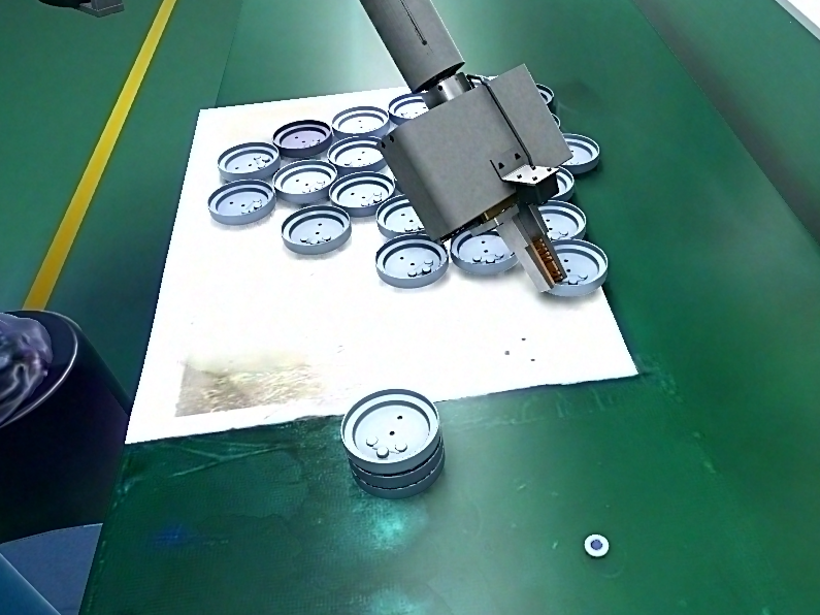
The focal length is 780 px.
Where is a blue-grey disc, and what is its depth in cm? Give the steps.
Location: (380, 423)
Opposite edges: (340, 430), (440, 430)
Span in the image = 440 - 340 = 100 px
True span ≈ 6.6 cm
Distance from the camera = focal length · true span / span in the image = 780 · 6.6 / 100 = 51.5 cm
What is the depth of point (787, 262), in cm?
67.2
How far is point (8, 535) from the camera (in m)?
1.162
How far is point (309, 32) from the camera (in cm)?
108.4
